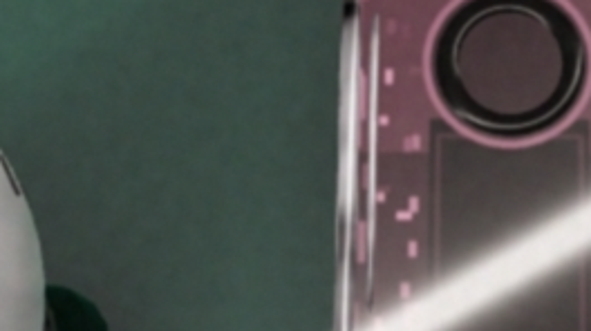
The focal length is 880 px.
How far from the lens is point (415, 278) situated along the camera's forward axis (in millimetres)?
102

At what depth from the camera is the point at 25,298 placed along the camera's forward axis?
0.311 feet

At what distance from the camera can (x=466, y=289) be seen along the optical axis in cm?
10.1

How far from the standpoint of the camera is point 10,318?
0.299 feet

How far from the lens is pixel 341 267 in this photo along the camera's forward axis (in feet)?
0.339

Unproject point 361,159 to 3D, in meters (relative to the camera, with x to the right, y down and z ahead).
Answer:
(0.008, -0.001, 0.106)

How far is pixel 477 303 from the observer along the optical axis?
100mm

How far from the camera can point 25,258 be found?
9.6cm

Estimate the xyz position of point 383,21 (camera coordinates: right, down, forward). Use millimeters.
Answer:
(11, -18, 108)

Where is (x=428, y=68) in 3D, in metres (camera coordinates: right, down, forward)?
(0.016, -0.012, 0.106)

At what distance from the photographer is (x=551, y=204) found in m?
0.100

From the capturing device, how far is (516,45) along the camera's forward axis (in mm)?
104
